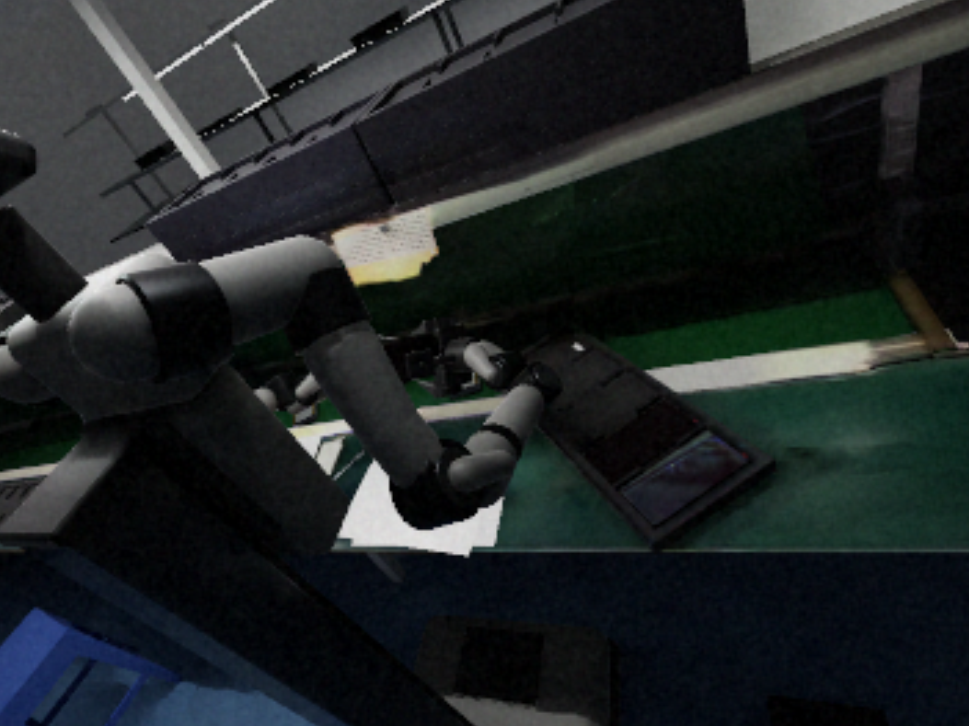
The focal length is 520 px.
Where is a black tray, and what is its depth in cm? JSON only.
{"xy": [581, 368], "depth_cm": 99.7}
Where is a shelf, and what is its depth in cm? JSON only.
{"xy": [801, 48], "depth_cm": 59.8}
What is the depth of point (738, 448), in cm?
73.3
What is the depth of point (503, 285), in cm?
128.0
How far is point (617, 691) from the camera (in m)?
1.163
